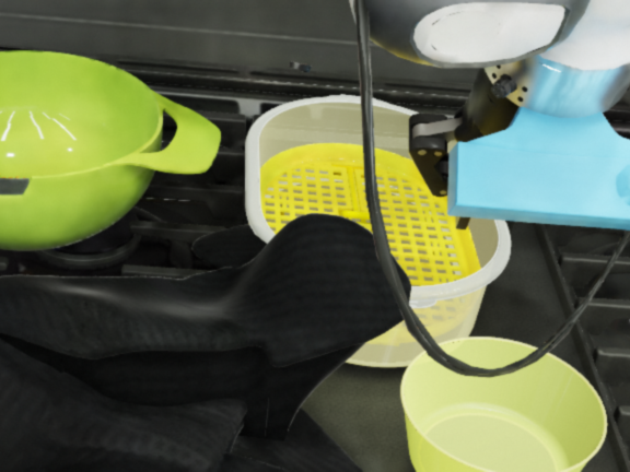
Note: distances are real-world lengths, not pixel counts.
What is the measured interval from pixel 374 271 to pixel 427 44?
155 mm

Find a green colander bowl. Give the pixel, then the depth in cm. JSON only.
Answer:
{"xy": [85, 129], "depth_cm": 92.0}

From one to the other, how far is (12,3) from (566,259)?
528 mm

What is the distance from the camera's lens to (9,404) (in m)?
0.629

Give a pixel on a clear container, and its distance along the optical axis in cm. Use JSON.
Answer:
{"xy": [286, 126], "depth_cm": 92.1}

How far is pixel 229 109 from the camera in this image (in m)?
1.055

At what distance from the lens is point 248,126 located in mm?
1054

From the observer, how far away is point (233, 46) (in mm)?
1097

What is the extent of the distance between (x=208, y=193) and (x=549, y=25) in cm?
41.9

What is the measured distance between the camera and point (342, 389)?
2.510ft

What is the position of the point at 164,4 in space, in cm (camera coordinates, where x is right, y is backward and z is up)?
(-13.2, -107.3, 20.4)

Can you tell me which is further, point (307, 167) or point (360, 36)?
point (307, 167)

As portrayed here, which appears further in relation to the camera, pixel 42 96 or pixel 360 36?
pixel 42 96

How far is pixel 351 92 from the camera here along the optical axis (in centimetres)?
108.4

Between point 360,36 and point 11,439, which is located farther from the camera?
point 11,439

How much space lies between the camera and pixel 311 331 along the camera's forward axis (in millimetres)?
654

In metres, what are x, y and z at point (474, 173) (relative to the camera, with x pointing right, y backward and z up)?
(0.084, -0.641, 0.033)

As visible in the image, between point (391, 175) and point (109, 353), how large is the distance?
1.223 ft

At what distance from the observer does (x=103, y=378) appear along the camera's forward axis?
651 millimetres
